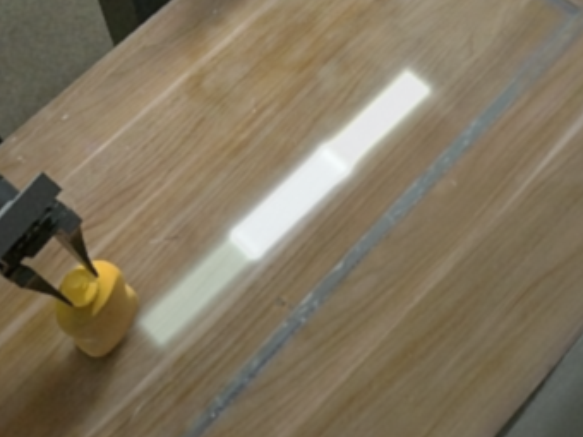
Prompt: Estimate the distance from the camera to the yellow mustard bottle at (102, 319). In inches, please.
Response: approx. 38.3 inches

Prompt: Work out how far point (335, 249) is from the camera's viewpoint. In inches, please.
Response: approx. 44.4 inches

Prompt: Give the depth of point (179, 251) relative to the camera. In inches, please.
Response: approx. 44.3 inches

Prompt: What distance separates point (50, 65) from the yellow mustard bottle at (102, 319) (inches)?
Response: approx. 55.5 inches

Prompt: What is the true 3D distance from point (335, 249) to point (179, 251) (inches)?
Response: approx. 8.1 inches

